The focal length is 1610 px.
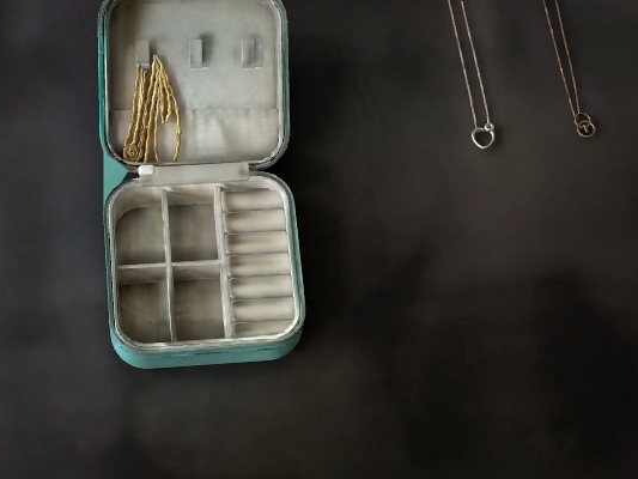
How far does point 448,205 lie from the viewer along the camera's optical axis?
2.822 feet

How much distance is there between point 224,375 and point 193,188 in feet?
0.32

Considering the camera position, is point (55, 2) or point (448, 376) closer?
point (448, 376)

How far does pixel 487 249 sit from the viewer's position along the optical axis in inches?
33.54

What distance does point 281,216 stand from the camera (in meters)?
0.82

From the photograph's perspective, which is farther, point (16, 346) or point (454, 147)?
point (454, 147)

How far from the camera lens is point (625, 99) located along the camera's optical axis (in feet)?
2.94

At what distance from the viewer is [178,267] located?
0.81 m

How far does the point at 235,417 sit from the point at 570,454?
0.17 metres

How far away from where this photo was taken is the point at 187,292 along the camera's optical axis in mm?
823

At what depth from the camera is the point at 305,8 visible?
0.90 meters

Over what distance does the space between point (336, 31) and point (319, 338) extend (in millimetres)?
181

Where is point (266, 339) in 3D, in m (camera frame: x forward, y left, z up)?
(0.789, 0.026, -0.049)

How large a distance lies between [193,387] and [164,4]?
0.20m

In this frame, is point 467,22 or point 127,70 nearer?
point 127,70

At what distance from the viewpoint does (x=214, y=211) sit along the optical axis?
0.84m

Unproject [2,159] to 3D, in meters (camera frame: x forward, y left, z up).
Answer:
(0.849, 0.167, 0.042)

